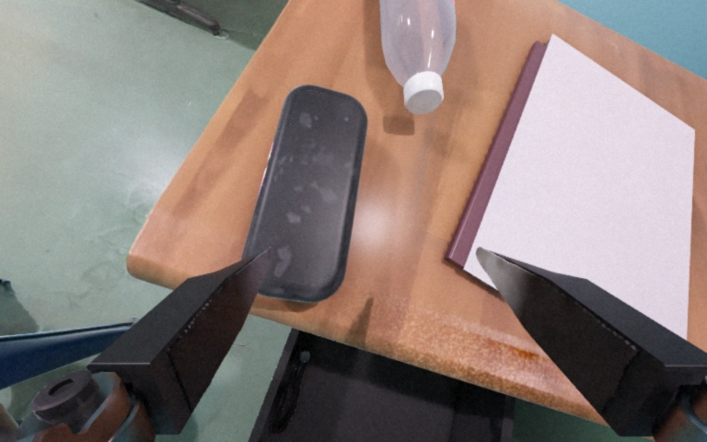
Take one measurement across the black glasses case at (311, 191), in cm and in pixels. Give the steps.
True size ≈ 14.4 cm
Opposite edges: (284, 300), (337, 91)
Size in the image = sqrt((337 - 284)^2 + (300 - 91)^2) = 216 px
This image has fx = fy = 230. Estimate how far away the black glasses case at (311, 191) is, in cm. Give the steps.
Depth = focal length * true size / size in the image = 230 * 14.4 / 216 = 15.3 cm
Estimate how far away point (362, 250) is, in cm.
17.9
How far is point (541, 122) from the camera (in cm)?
23.9
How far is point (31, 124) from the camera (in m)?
0.800
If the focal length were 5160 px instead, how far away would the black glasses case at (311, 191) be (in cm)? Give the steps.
Depth = focal length * true size / size in the image = 5160 * 14.4 / 216 = 344.0 cm
